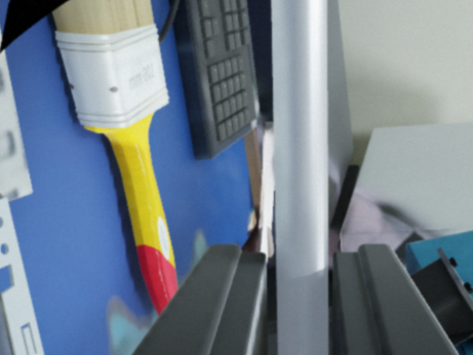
(1) how much further does the gripper need to advance to be level with the paintbrush at column 104, row 80
(A) 34 cm
(B) 65 cm
Solution: A
(2) need the TCP aimed at the paintbrush at column 104, row 80, camera frame up or down?
(A) up
(B) down
Solution: A
(3) Does reaching the paintbrush at column 104, row 80 mean moving the hand left or right?
(A) left
(B) right
Solution: A
